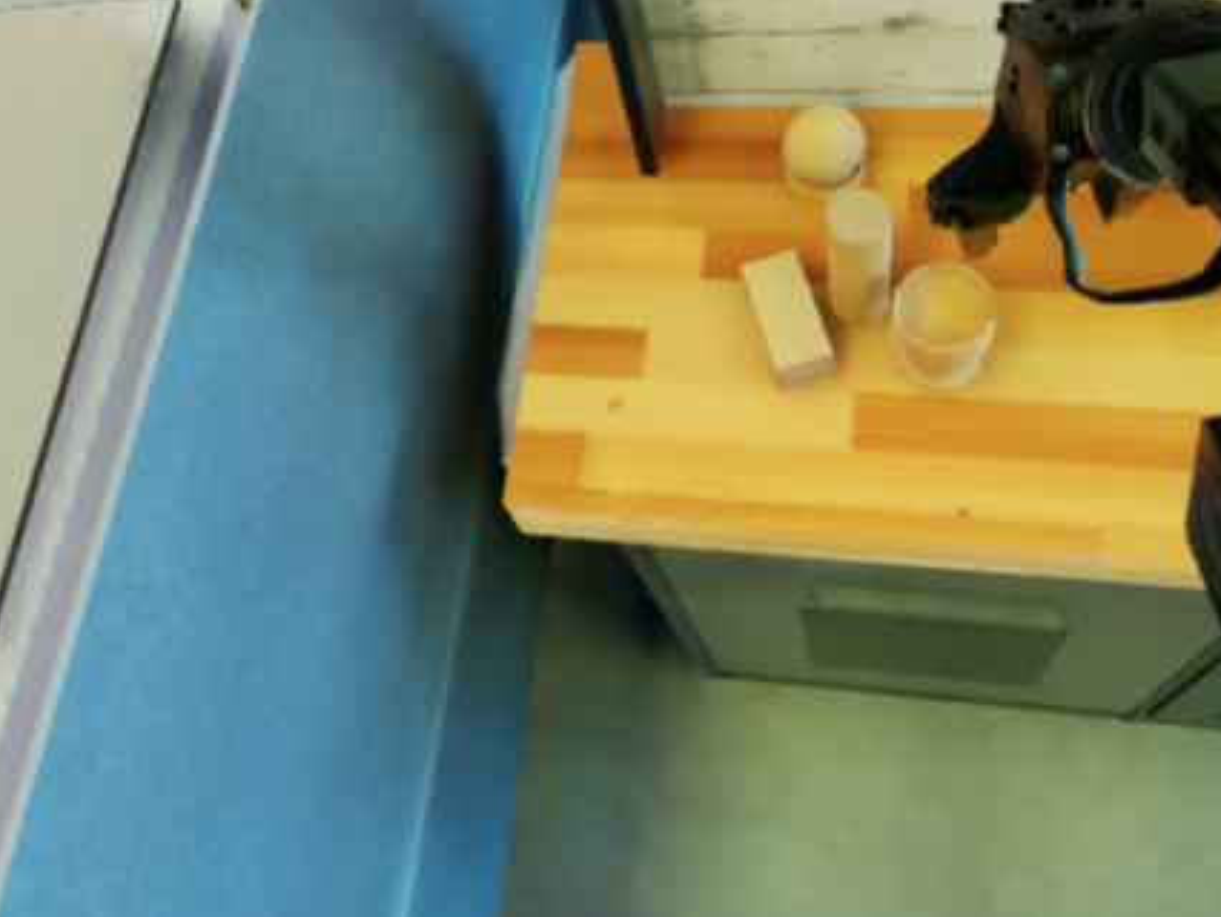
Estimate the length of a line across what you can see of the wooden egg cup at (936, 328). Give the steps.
Actual span: about 4.6 cm
Edge pixels: (892, 328), (994, 328)
Apparent span = 994 - 892 = 102 px
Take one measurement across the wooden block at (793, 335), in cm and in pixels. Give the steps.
Actual span: about 6.6 cm
Edge pixels: (767, 258), (809, 383)
Apparent span = sqrt((809 - 767)^2 + (383 - 258)^2) = 132 px
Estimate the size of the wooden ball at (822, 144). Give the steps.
Actual span: about 4.2 cm
Edge pixels: (783, 144), (864, 144)
Apparent span = 864 - 783 = 81 px
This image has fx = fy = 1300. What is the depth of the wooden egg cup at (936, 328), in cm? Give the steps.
Depth = focal length * actual span / apparent span = 1300 * 4.6 / 102 = 58.6 cm
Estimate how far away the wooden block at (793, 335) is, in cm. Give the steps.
Depth = focal length * actual span / apparent span = 1300 * 6.6 / 132 = 65.0 cm
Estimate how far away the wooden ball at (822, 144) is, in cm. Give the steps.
Depth = focal length * actual span / apparent span = 1300 * 4.2 / 81 = 67.4 cm
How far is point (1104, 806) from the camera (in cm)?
103.2
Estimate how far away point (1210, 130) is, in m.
0.291
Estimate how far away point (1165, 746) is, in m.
1.043
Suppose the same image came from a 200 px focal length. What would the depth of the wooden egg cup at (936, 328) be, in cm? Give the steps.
Depth = focal length * actual span / apparent span = 200 * 4.6 / 102 = 9.0 cm
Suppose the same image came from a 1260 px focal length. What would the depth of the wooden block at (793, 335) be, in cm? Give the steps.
Depth = focal length * actual span / apparent span = 1260 * 6.6 / 132 = 63.0 cm
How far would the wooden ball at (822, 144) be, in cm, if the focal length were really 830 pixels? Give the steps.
Depth = focal length * actual span / apparent span = 830 * 4.2 / 81 = 43.0 cm
